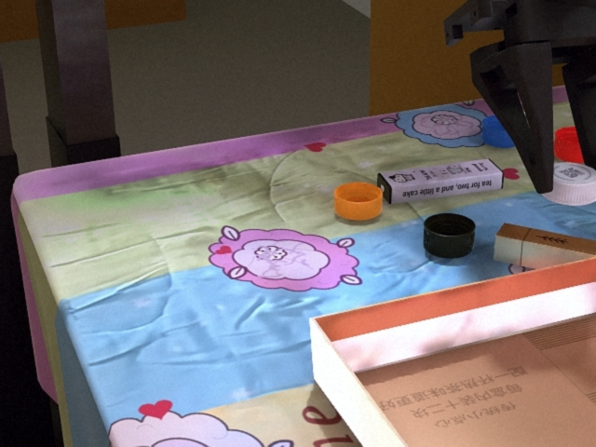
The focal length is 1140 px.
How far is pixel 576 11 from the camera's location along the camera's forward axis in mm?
576

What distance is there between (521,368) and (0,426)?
709mm

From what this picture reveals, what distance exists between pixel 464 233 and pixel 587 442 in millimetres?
200

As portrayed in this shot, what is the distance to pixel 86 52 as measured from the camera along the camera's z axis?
99.7cm

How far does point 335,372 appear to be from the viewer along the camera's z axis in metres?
0.521

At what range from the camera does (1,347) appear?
1.083 m

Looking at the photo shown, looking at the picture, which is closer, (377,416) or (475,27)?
(377,416)

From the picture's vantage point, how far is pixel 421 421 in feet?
1.719

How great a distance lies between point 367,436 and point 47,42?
636 millimetres

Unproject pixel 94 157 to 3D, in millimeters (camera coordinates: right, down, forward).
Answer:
(-186, -60, 1040)

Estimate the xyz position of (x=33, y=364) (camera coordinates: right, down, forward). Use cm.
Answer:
(-25.7, 13.7, 110.6)

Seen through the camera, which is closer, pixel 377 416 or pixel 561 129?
pixel 377 416

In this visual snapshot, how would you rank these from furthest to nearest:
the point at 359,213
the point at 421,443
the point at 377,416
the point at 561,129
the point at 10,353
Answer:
the point at 10,353
the point at 561,129
the point at 359,213
the point at 421,443
the point at 377,416

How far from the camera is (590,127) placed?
61.6 centimetres

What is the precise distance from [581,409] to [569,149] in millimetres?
290

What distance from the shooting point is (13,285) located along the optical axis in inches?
41.77

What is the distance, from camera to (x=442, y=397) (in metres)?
0.540

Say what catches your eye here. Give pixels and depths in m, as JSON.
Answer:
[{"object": "lavender rectangular case", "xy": [460, 184], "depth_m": 0.736}, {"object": "black bottle cap", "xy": [448, 237], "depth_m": 0.657}, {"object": "yellow-orange bottle cap", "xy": [361, 196], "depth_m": 0.732}]
